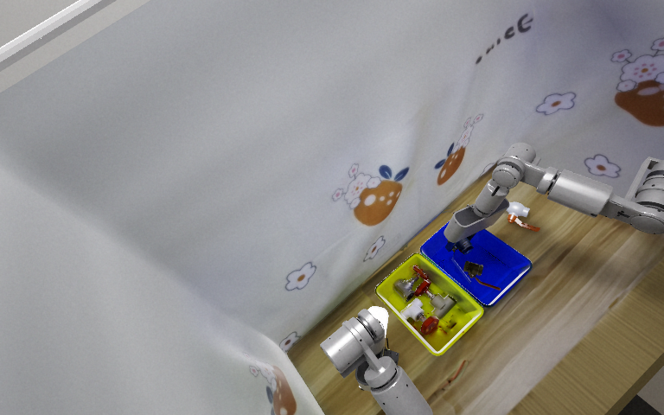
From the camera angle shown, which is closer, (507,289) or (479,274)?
(507,289)

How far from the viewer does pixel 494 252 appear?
1082 mm

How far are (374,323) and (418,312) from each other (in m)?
0.431

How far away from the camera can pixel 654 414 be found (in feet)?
3.730

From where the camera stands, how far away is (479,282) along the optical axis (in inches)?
41.41

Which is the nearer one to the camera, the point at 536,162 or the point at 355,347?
the point at 355,347

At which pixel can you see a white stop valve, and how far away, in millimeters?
(417, 313), 1028 millimeters

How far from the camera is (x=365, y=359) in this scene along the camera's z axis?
25.63 inches

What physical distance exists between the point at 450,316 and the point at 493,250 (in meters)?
0.235

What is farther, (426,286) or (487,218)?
(426,286)

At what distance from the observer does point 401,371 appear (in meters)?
0.647

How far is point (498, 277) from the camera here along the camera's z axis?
3.477ft

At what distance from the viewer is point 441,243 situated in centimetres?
114.4

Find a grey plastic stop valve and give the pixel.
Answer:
(437, 311)

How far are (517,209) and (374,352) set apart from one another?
681 millimetres

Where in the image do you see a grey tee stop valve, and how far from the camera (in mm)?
(405, 285), 1088 mm

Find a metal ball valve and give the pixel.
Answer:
(462, 246)

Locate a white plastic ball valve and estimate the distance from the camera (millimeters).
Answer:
(513, 217), 1129 millimeters

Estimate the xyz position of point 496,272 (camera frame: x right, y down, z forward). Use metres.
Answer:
(0.480, 0.190, 1.068)

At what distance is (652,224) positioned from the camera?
696 mm

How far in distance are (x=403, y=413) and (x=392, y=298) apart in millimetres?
505

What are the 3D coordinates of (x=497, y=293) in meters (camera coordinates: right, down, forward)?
(0.467, 0.242, 1.033)
